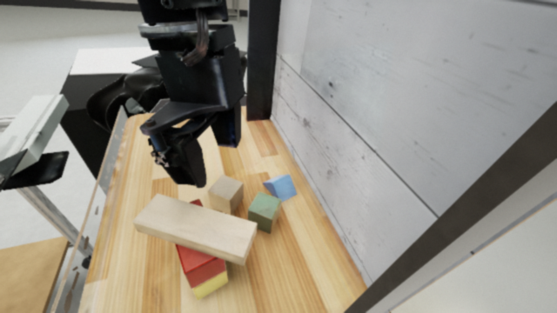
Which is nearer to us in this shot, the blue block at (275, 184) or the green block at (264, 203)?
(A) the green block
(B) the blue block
A
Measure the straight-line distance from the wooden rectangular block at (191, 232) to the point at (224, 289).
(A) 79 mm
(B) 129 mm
A
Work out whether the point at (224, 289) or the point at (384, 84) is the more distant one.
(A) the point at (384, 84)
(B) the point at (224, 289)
B
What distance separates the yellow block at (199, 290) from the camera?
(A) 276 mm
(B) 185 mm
B
